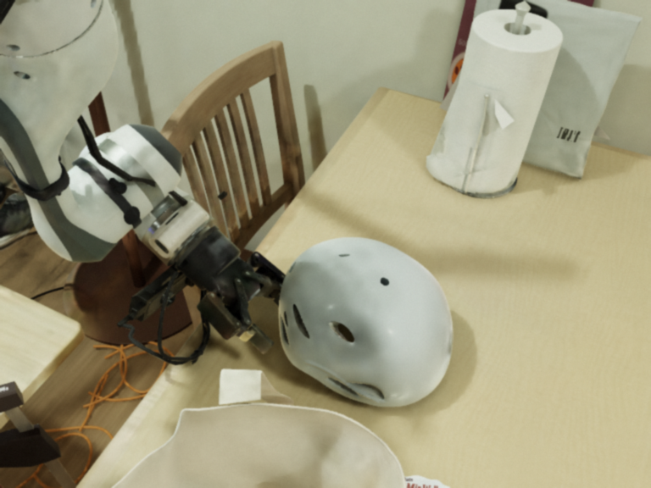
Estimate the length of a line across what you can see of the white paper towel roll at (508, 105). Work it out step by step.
Actual size: about 13.8 cm
Endpoints: (457, 88), (537, 115)
Size in the image = sqrt((537 - 457)^2 + (115 - 88)^2) = 84 px
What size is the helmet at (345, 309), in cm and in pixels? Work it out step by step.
Actual size: about 23.9 cm
Endpoints: (284, 279), (449, 361)
Size in the image = sqrt((449 - 284)^2 + (361 - 279)^2) = 184 px
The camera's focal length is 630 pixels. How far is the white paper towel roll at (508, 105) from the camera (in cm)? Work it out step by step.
Depth = focal length * actual size / size in the image = 630 * 13.8 / 84 = 103.5 cm
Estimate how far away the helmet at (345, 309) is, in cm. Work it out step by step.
Depth = focal length * actual size / size in the image = 630 * 23.9 / 184 = 81.8 cm
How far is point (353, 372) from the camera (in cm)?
77.2
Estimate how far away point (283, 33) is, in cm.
140.0
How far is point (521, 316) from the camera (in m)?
0.949
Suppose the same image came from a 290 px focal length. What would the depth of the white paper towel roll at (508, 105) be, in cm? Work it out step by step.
Depth = focal length * actual size / size in the image = 290 * 13.8 / 84 = 47.6 cm
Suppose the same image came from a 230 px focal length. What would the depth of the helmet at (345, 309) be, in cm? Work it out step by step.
Depth = focal length * actual size / size in the image = 230 * 23.9 / 184 = 29.9 cm
